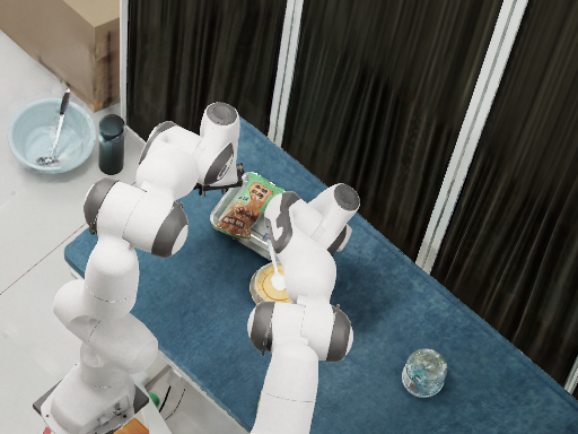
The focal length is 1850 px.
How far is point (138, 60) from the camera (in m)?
5.018
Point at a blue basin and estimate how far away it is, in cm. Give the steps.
Location: (76, 137)
Opposite edges: (6, 136), (95, 136)
Size in pixels = 95 - 6 = 89 px
Physical size ≈ 25.6 cm
Depth = focal length × physical size / size in pixels = 1850 × 25.6 / 89 = 532.1 cm
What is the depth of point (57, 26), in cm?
529.3
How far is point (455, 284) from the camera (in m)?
4.706
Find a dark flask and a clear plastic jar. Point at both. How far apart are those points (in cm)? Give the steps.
Dark flask: at (112, 161), depth ≈ 532.4 cm
Clear plastic jar: at (416, 376), depth ≈ 428.6 cm
Gap in the image plane ≈ 96.2 cm
Depth gap = 532.4 - 428.6 = 103.8 cm
Total distance = √(gap in the image plane² + depth gap²) = √(96.2² + 103.8²) = 141.5 cm
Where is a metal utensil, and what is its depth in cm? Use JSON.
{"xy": [51, 159], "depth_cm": 538.1}
